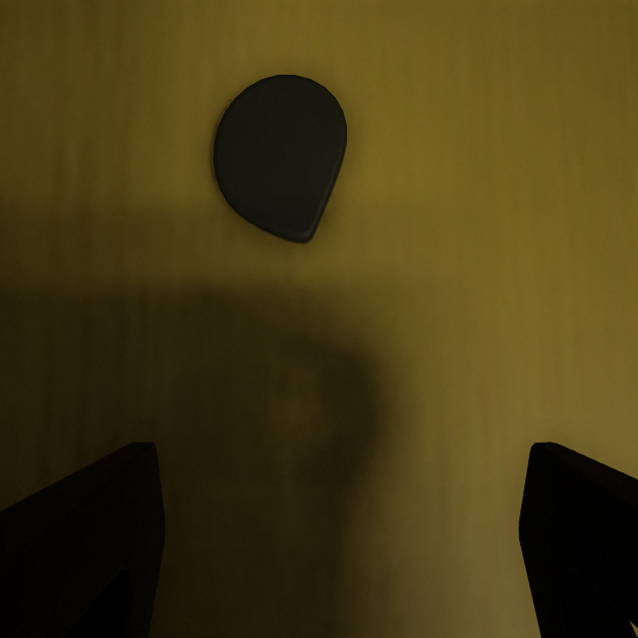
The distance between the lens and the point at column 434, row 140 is 4.7 inches.
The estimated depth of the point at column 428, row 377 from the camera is 4.6 inches.
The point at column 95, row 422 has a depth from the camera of 4.6 inches.
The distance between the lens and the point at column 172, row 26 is 4.8 inches.
